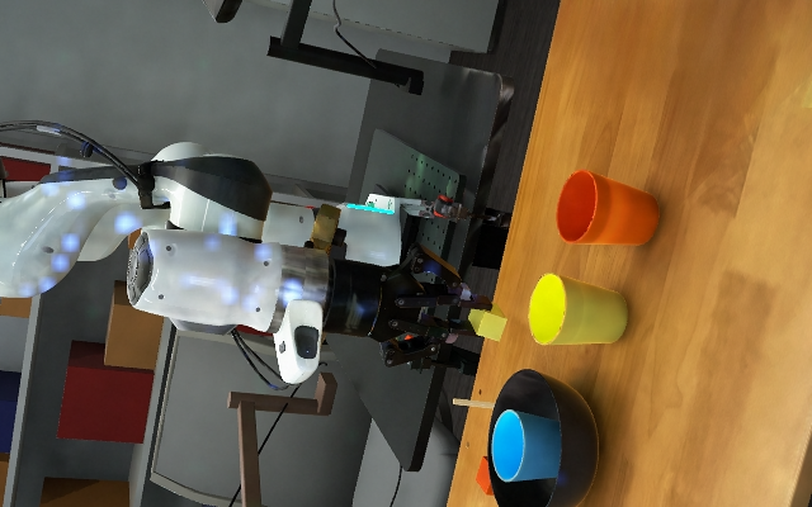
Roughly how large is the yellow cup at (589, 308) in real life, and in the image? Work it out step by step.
True span ≈ 10.3 cm
Opposite edges: (529, 308), (626, 308)
Apparent span = 626 - 529 = 97 px
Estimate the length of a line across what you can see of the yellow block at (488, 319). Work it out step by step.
True span ≈ 4.1 cm
Opposite edges: (469, 313), (504, 325)
Apparent span = √((504 - 469)² + (325 - 313)²) = 37 px
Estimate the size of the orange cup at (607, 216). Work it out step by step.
True span ≈ 10.4 cm
Opposite edges: (558, 200), (654, 232)
Apparent span = √((654 - 558)² + (232 - 200)²) = 101 px
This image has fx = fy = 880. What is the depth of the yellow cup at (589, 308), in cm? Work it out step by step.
Distance = focal length · true span / apparent span = 880 · 10.3 / 97 = 93.4 cm
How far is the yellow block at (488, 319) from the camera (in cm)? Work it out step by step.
Distance = focal length · true span / apparent span = 880 · 4.1 / 37 = 97.5 cm
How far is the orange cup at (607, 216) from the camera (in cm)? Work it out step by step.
Distance = focal length · true span / apparent span = 880 · 10.4 / 101 = 90.6 cm
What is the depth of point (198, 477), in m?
2.309
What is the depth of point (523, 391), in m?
1.032
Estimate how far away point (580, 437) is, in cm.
90.7
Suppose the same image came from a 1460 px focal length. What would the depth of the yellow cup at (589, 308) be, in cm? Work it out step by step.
Distance = focal length · true span / apparent span = 1460 · 10.3 / 97 = 155.0 cm
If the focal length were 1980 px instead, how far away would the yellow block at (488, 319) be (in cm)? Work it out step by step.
Distance = focal length · true span / apparent span = 1980 · 4.1 / 37 = 219.4 cm
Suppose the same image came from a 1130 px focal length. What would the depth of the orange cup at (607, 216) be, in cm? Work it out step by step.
Distance = focal length · true span / apparent span = 1130 · 10.4 / 101 = 116.4 cm
